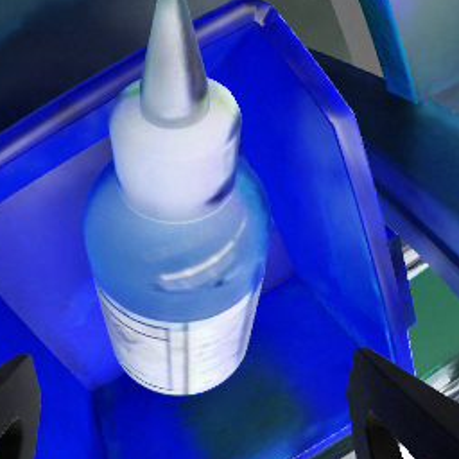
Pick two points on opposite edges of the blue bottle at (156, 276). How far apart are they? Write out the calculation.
True size ≈ 4.9 cm
Edges: (93, 277), (263, 275)
Size in the image = √((263 − 93)² + (277 − 275)²) = 170 px
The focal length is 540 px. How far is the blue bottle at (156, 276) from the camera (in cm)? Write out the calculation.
Depth = focal length × true size / size in the image = 540 × 4.9 / 170 = 15.6 cm
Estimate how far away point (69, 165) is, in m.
0.197
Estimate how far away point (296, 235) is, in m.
0.217
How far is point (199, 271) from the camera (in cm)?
13.7
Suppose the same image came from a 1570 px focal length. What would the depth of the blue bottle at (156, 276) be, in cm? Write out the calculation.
Depth = focal length × true size / size in the image = 1570 × 4.9 / 170 = 45.3 cm
